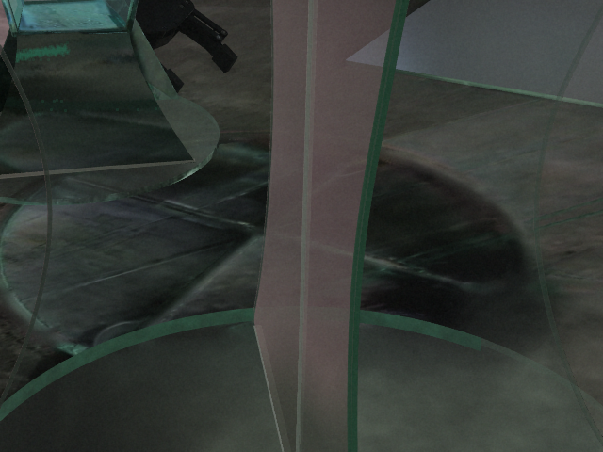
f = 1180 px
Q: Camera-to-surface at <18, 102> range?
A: approx. 0.819 m
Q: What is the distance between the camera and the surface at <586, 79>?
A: approx. 1.054 m
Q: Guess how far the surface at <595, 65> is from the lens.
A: approx. 1.090 m
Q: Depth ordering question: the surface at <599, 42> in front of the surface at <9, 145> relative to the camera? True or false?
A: false
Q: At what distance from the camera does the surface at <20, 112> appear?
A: approx. 0.822 m
